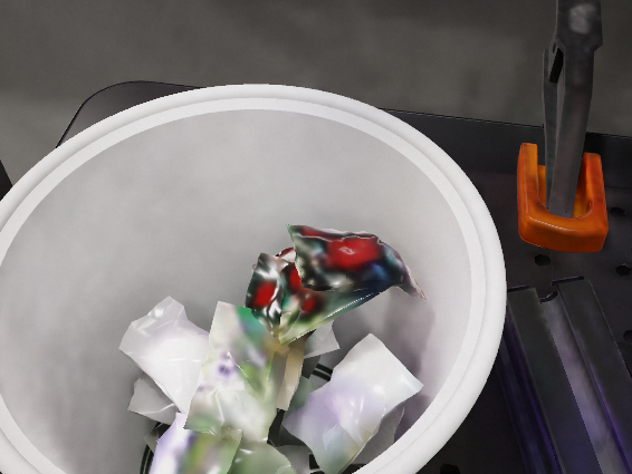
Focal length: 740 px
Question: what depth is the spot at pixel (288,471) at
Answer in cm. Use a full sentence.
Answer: The distance from the camera to the spot at pixel (288,471) comes out to 13.8 centimetres.

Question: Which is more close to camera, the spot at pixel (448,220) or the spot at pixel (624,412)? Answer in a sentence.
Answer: When the spot at pixel (448,220) and the spot at pixel (624,412) are compared by distance to the camera, the closer is the spot at pixel (448,220).

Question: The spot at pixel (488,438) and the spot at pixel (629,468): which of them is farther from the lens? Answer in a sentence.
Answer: From the camera's viewpoint, the farther of the spot at pixel (488,438) and the spot at pixel (629,468) is the spot at pixel (488,438).

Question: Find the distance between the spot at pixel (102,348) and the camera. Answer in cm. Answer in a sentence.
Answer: In camera coordinates, the spot at pixel (102,348) has a depth of 16.5 centimetres.

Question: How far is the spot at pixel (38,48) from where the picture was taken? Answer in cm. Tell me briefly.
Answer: The depth of the spot at pixel (38,48) is 120.0 centimetres.

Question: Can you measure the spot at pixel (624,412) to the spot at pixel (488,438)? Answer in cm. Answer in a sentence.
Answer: The spot at pixel (488,438) lies at a distance from the spot at pixel (624,412) of about 3.8 centimetres.

